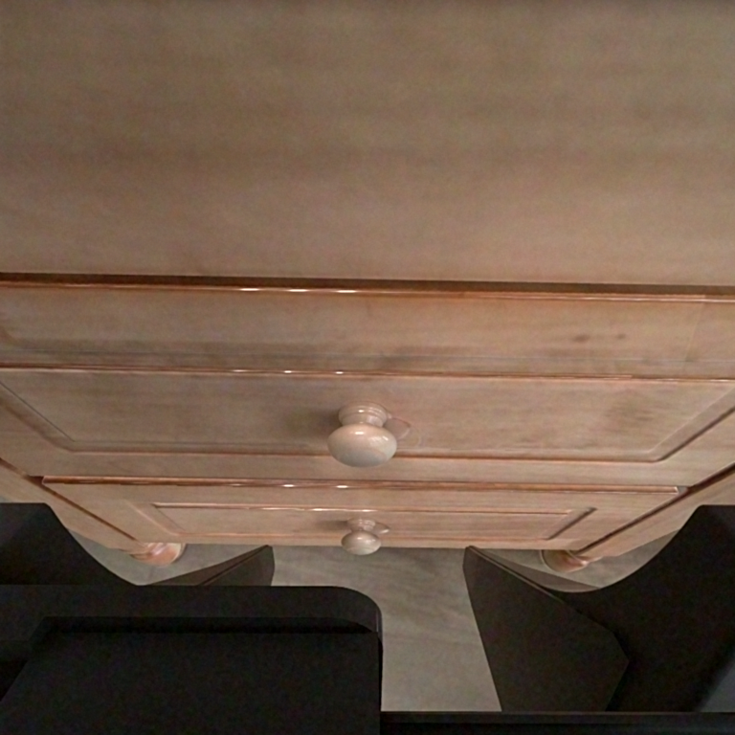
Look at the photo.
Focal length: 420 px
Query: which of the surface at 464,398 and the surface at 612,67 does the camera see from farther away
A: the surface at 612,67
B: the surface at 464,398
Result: B
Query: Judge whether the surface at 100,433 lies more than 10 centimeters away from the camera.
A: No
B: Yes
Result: B
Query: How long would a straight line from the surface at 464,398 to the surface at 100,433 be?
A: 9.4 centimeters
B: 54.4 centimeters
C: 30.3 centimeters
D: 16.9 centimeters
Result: D
